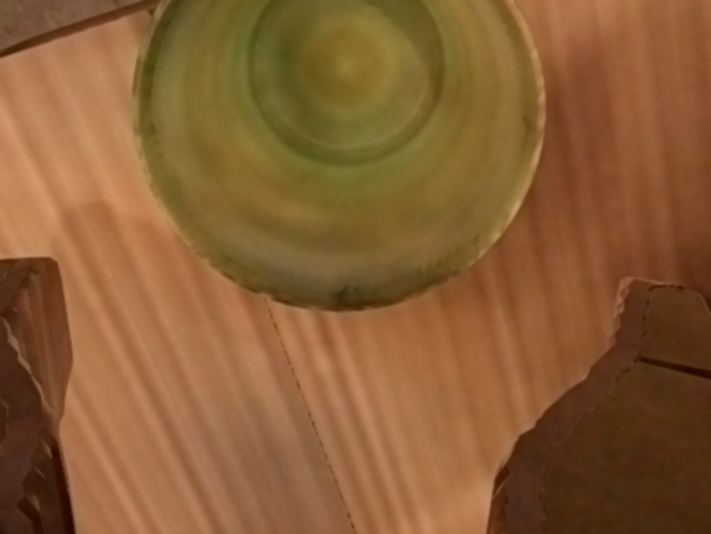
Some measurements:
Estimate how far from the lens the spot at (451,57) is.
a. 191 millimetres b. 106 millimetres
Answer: a
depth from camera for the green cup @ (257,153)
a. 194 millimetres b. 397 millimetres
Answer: a
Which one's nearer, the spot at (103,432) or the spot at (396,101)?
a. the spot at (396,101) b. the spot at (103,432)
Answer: a
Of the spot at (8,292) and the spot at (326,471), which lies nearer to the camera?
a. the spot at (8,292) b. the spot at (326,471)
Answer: a
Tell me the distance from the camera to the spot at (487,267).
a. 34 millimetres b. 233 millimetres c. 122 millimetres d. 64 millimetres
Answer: b
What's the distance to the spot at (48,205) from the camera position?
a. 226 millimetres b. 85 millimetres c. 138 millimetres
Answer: a
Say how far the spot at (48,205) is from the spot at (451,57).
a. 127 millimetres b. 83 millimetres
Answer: a
